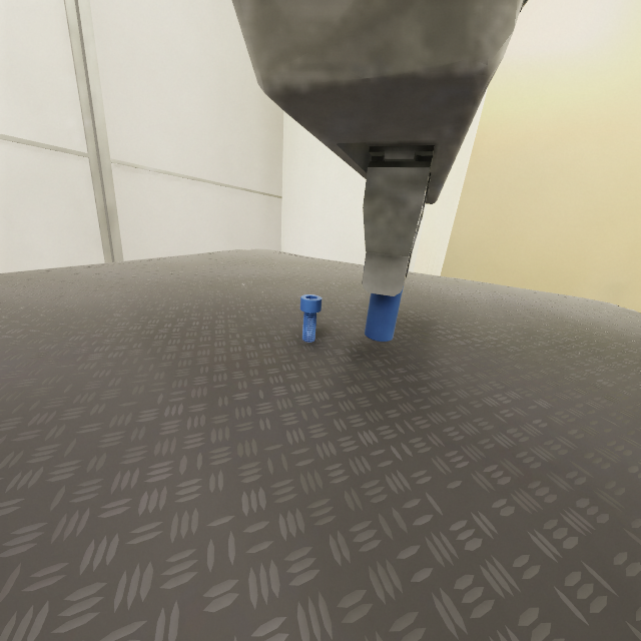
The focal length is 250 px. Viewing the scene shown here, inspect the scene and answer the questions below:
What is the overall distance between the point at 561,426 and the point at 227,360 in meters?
0.153

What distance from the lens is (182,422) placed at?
9.1cm

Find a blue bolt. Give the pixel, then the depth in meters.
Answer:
[307, 305], 0.145 meters

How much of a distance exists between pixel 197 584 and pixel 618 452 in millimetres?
143

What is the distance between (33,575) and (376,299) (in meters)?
0.133

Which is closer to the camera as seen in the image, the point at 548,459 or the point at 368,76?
the point at 368,76

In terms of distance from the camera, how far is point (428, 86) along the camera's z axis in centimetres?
3.4

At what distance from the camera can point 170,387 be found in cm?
10.9

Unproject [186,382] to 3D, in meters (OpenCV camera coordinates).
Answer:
(-0.060, 0.027, 0.112)

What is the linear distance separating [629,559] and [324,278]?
0.304 m

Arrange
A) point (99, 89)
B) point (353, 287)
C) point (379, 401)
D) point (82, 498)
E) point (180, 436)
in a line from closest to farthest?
point (82, 498) → point (180, 436) → point (379, 401) → point (353, 287) → point (99, 89)

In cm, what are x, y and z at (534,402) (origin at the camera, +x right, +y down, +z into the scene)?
(10.1, 3.8, 11.9)

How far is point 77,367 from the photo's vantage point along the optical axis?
0.116 m

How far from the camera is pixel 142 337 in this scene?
0.148 meters

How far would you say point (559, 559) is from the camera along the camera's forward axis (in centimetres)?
6.1

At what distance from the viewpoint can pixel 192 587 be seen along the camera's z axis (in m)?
0.052

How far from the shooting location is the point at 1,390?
3.90 inches
